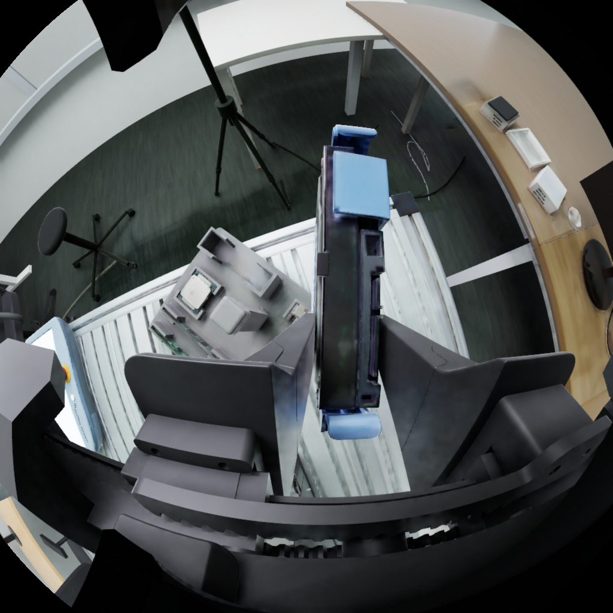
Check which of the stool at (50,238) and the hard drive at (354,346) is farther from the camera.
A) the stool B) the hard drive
A
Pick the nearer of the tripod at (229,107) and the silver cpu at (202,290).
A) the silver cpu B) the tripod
A
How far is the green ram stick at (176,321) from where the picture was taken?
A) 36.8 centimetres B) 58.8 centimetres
A
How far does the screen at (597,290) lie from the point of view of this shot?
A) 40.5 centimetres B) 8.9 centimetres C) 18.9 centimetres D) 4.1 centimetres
A
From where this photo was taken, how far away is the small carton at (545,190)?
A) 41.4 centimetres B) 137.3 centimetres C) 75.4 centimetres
A
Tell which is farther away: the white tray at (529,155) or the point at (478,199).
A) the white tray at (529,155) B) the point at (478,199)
B
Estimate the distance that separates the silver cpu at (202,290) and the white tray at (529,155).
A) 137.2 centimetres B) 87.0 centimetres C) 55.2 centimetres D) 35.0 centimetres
B
